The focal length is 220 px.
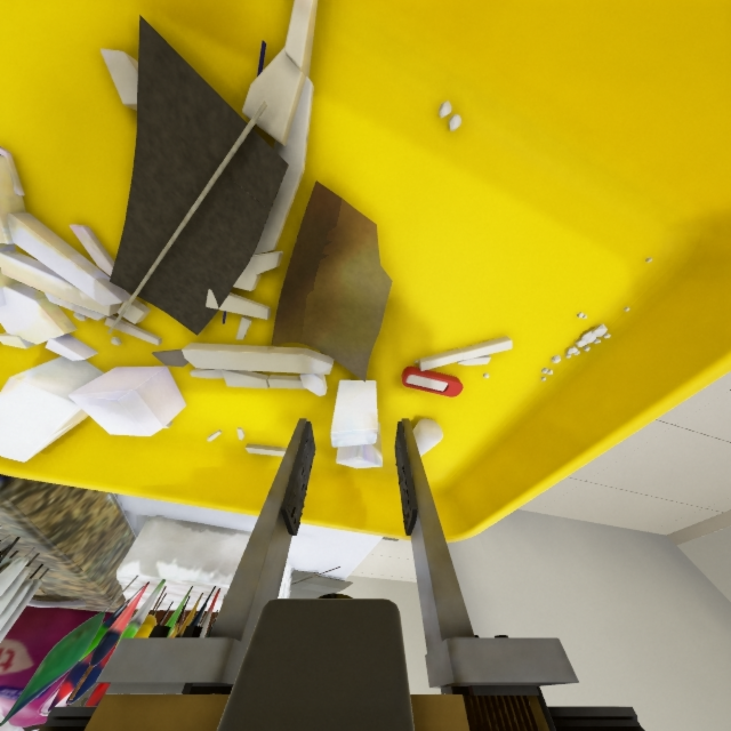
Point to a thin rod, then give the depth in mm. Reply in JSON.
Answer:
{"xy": [133, 297], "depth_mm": 106}

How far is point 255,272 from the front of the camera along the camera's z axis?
102 mm

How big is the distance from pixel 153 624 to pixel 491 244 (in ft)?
1.369

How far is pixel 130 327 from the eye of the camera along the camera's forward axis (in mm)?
120

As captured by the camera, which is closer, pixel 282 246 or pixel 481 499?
pixel 282 246

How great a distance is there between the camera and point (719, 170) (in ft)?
0.239

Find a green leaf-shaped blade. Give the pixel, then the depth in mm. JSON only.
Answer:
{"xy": [70, 644], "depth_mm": 173}

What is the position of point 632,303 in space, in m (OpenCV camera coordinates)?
(0.134, -0.031, 0.111)

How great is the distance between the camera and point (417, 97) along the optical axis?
0.249ft

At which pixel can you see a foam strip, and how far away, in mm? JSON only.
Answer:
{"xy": [435, 361], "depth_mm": 128}

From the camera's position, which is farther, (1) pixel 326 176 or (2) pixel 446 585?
(1) pixel 326 176

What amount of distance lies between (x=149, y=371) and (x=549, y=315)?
0.230 metres

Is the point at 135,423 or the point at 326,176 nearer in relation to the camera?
the point at 326,176

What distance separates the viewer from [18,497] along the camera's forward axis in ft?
0.470

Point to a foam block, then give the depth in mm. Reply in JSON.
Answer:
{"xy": [139, 411], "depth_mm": 124}

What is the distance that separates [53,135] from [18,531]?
0.843ft

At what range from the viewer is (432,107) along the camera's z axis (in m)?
0.077

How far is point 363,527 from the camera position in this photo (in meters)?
0.179

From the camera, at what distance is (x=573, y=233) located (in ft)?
0.320

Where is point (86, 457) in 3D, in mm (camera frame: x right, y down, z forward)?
(-188, 62, 149)

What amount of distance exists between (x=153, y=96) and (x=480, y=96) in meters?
0.107
